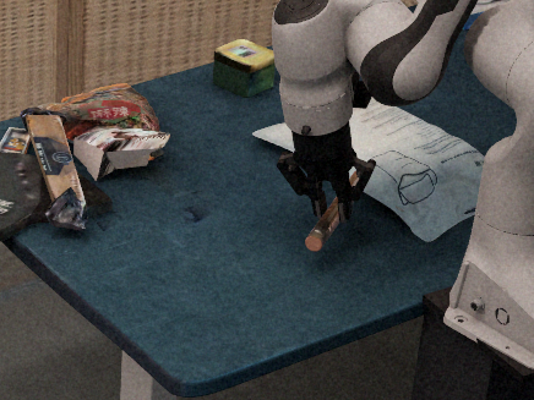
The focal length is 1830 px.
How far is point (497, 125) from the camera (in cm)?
280.6
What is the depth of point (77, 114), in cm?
272.8
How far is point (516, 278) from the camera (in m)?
2.276
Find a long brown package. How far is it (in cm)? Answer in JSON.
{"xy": [55, 163], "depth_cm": 258.6}
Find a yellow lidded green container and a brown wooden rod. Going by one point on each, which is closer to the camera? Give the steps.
Yellow lidded green container: at (228, 75), depth ≈ 286.7 cm
Brown wooden rod: at (317, 231), depth ≈ 241.8 cm
Depths: 241.8 < 286.7
Closer: brown wooden rod
